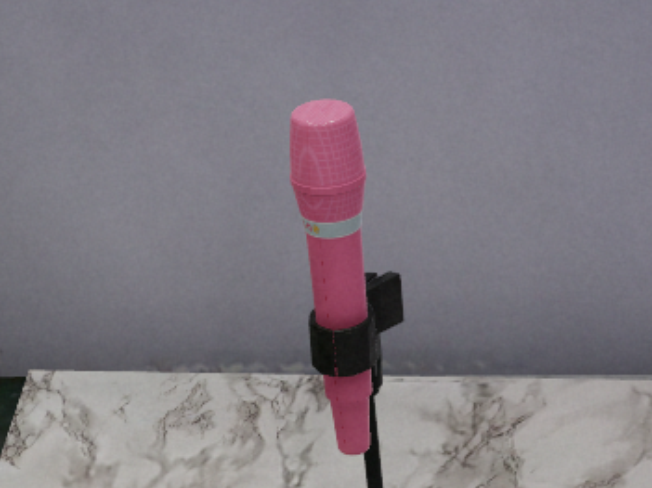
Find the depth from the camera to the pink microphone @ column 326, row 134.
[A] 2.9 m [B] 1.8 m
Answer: A
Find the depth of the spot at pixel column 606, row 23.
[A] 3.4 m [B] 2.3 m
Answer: A
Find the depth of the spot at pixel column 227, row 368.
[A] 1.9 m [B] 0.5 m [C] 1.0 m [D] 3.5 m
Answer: D
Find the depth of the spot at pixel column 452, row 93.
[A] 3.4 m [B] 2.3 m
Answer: A
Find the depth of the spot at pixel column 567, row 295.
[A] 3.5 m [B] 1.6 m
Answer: A
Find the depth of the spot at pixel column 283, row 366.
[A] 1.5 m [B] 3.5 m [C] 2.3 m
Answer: B
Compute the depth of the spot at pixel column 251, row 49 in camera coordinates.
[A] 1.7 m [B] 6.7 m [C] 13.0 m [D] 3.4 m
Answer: D
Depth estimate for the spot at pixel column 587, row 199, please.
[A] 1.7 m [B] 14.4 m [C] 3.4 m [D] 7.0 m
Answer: C
